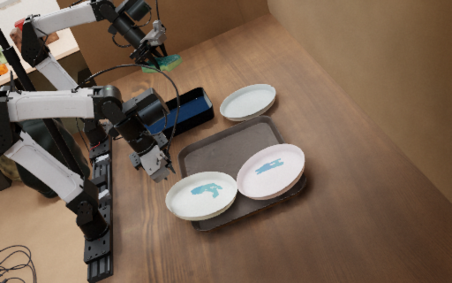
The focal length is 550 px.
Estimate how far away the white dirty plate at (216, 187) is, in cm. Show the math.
Physical size ~ 17.7 cm
Opposite edges: (167, 195), (235, 195)
Size in pixels = 235 - 167 = 68 px
Depth = focal length * physical size / size in pixels = 550 * 17.7 / 68 = 143.2 cm
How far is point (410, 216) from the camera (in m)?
1.11
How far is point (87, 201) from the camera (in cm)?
131.9
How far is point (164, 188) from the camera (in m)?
1.51
